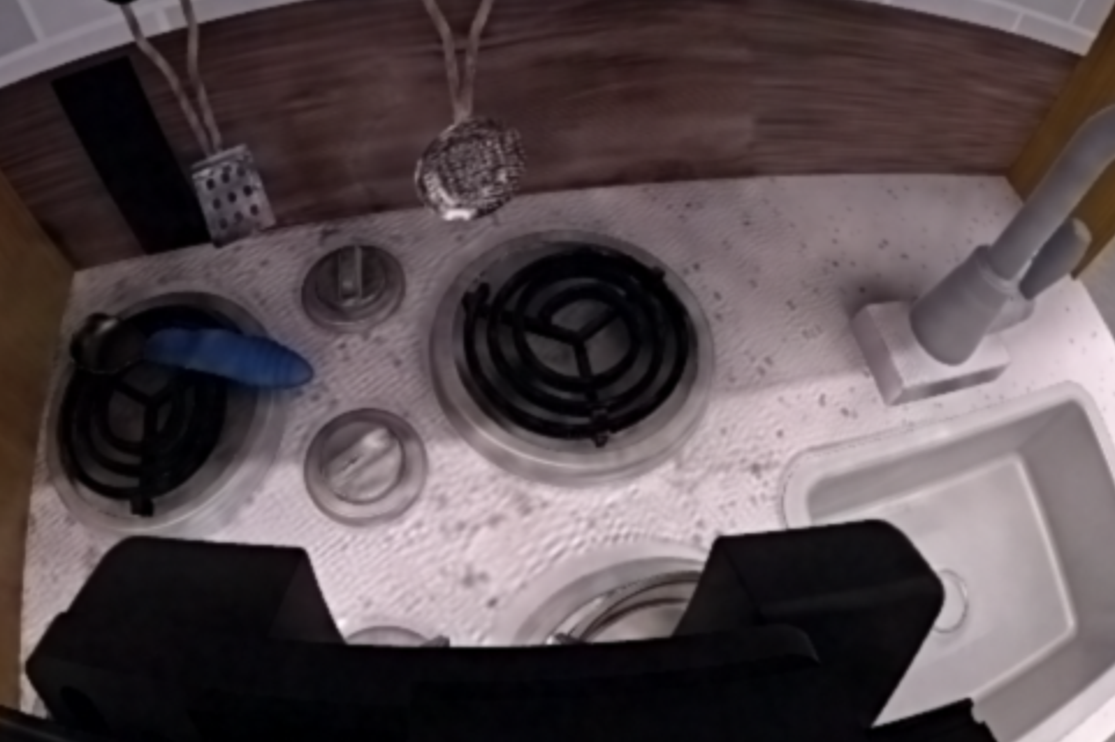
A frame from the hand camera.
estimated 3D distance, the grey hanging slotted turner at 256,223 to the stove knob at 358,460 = 11.2 cm
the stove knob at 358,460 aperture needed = 3.6 cm
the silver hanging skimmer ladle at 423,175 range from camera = 23.6 cm
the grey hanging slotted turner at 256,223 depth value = 25.6 cm
